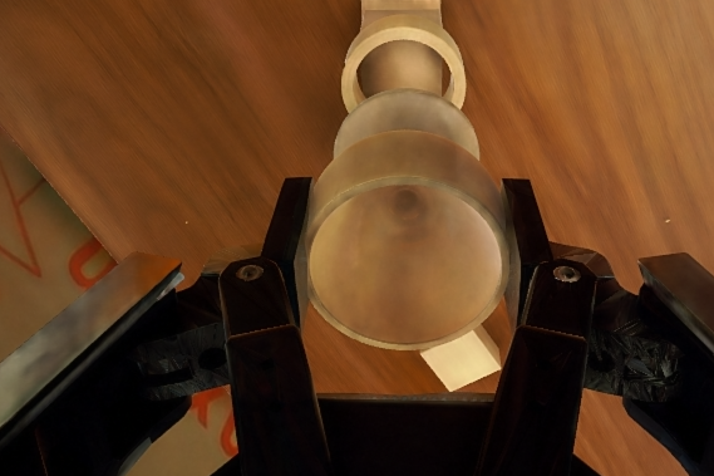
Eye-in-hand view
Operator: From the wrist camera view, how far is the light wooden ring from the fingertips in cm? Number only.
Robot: 7.2
